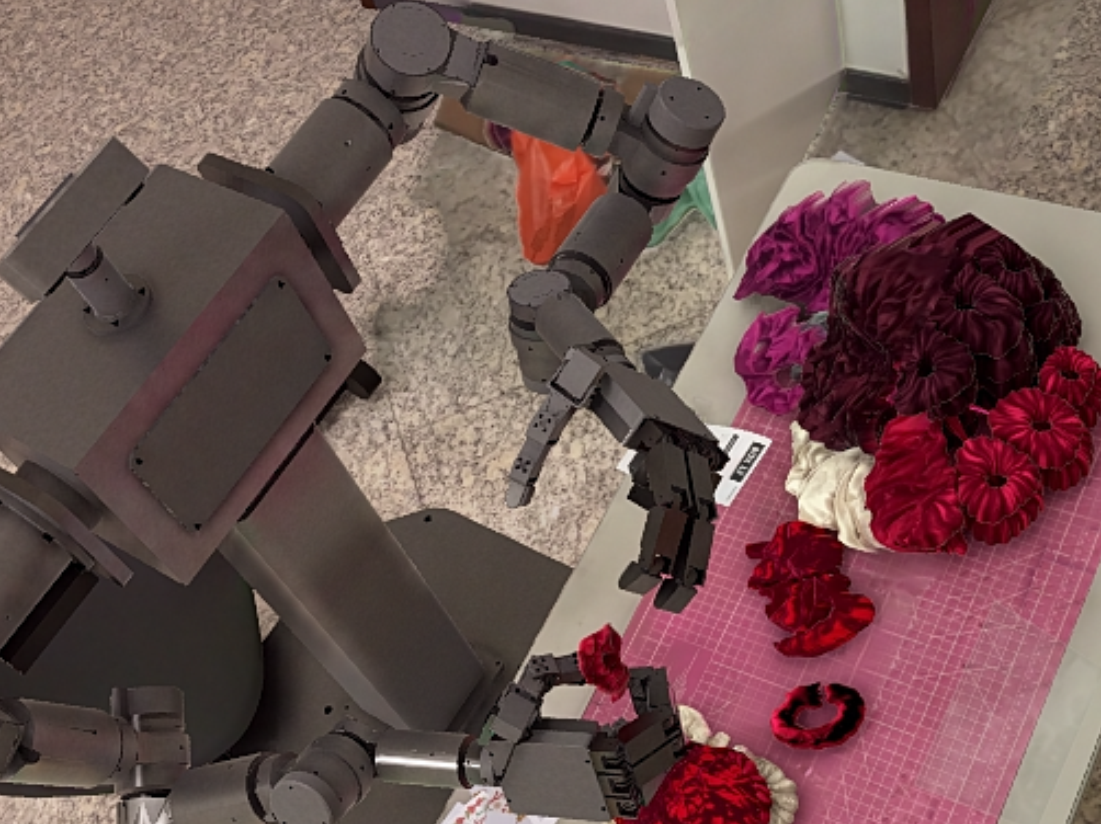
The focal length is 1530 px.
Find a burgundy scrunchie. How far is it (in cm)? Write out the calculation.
Position in the image: (913, 345)
Endpoints: (913, 415), (939, 330)
Size in pixels = √((939 − 913)² + (415 − 330)²) = 89 px
Actual size ≈ 9.9 cm
Distance = focal length × actual size / size in pixels = 1530 × 9.9 / 89 = 170.2 cm
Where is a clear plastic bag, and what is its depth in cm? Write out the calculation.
Position in the image: (1016, 728)
Endpoints: (954, 692), (1074, 744)
Size in pixels = √((1074 − 954)² + (744 − 692)²) = 131 px
Actual size ≈ 12.7 cm
Distance = focal length × actual size / size in pixels = 1530 × 12.7 / 131 = 148.3 cm
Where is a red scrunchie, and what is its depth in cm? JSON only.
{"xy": [606, 673], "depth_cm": 134.7}
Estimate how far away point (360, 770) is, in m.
1.419
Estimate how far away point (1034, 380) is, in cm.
173.0
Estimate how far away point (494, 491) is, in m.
2.799
